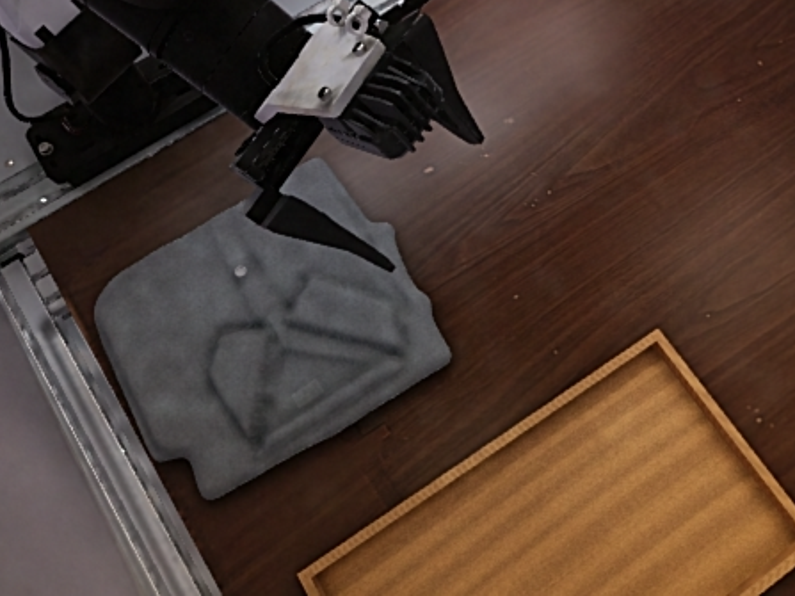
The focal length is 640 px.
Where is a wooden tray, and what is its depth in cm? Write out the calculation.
Location: (383, 523)
Opposite edges: (301, 578), (656, 334)
Span in the image = √((656 - 301)² + (578 - 334)²) = 431 px
True span ≈ 36.4 cm
Distance from the camera = focal length × true span / span in the image = 640 × 36.4 / 431 = 54.1 cm
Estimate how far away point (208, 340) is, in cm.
58.3
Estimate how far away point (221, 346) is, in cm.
57.1
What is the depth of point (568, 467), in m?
0.56
